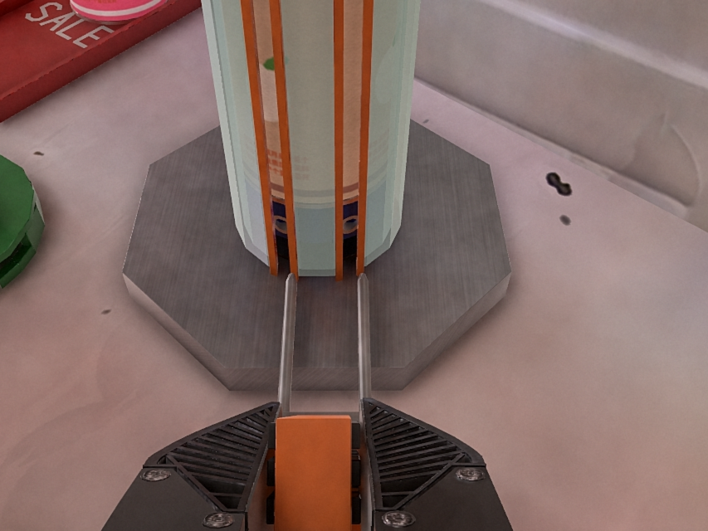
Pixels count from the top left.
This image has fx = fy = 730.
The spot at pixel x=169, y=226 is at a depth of 30.8 cm.
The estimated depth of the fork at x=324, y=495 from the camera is 15.2 cm.
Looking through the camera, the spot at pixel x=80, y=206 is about 33.9 cm away.
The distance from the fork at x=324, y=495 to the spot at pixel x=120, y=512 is 4.2 cm.
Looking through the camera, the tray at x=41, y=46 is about 41.7 cm away.
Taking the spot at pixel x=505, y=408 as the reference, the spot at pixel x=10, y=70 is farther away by 13.0 cm.
